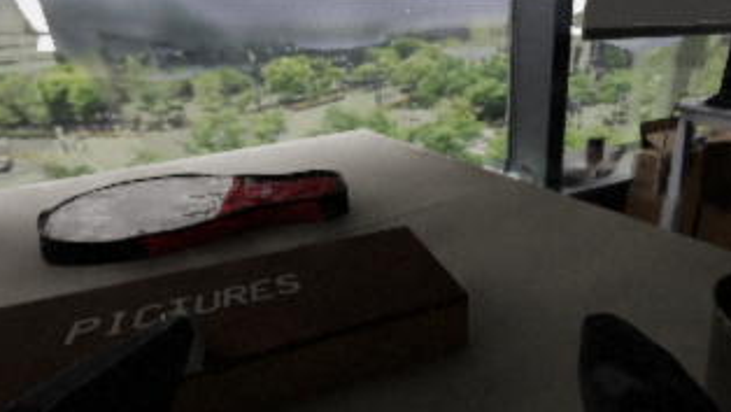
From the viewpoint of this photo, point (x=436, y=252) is 0.36 meters away.
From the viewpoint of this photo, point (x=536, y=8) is 1.18 meters away.
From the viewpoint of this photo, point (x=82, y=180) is 0.65 meters away.
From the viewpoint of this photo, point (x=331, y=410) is 0.22 meters away.
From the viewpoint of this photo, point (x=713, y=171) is 1.25 meters away.
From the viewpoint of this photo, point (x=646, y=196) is 1.37 meters away.
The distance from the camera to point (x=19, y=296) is 0.37 meters.
